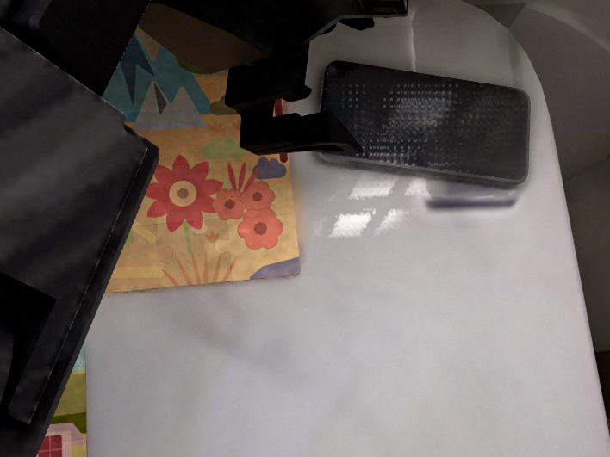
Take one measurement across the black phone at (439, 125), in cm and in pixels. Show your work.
Physical size ≈ 17.3 cm
Edges: (319, 109), (529, 137)
Size in pixels = √((529 - 319)² + (137 - 109)²) = 212 px
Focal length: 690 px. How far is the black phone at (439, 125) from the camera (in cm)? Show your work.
Depth = focal length · physical size / size in pixels = 690 · 17.3 / 212 = 56.3 cm
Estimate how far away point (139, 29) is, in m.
0.539
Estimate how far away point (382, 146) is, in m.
0.539
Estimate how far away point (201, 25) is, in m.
0.374
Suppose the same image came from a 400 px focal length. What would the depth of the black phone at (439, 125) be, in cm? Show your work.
Depth = focal length · physical size / size in pixels = 400 · 17.3 / 212 = 32.6 cm
